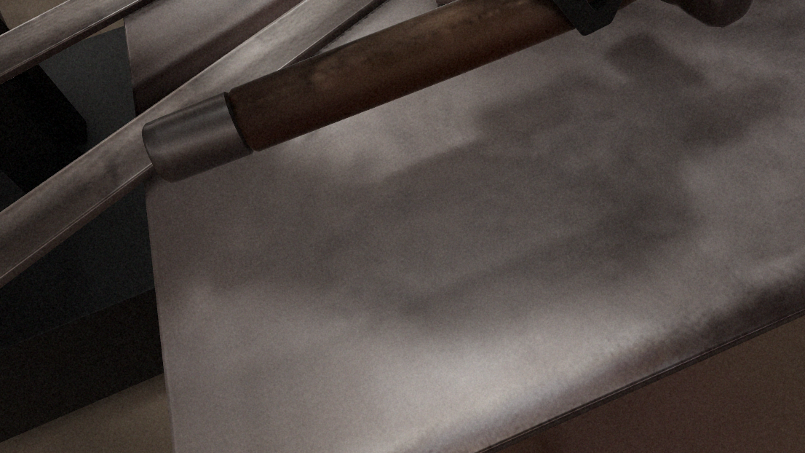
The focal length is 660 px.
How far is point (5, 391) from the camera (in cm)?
91.4
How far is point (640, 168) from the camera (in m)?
0.314
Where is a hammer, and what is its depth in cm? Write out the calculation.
Position in the image: (412, 50)
Edge pixels: (343, 44), (368, 109)
Size in pixels = sqrt((368 - 343)^2 + (109 - 44)^2) = 70 px
Real size ≈ 2.9 cm
Depth = focal length * real size / size in pixels = 660 * 2.9 / 70 = 27.3 cm
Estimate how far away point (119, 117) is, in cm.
109.5
